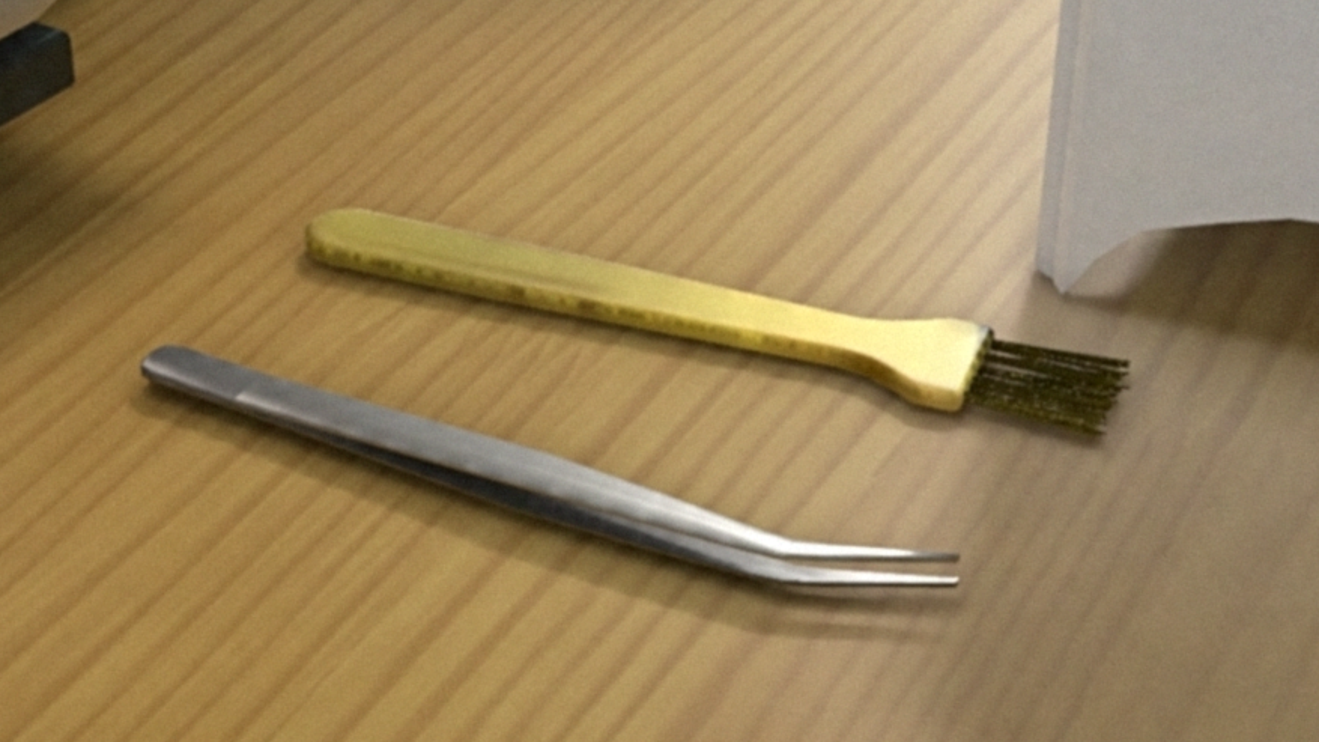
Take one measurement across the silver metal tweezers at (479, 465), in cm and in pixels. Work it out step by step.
True span ≈ 11.3 cm
Edges: (141, 375), (937, 588)
Span in the image = √((937 - 141)² + (588 - 375)²) = 824 px
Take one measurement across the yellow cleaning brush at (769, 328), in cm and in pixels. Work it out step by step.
True span ≈ 12.1 cm
Edges: (305, 235), (1114, 397)
Span in the image = √((1114 - 305)² + (397 - 235)²) = 825 px
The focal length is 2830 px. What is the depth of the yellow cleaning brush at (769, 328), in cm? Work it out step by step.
Depth = focal length × true span / span in the image = 2830 × 12.1 / 825 = 41.5 cm
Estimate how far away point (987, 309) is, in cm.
41.6
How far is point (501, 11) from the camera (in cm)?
49.0
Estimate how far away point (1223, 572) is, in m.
0.364
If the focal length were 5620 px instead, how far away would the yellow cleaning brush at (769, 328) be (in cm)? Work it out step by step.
Depth = focal length × true span / span in the image = 5620 × 12.1 / 825 = 82.4 cm
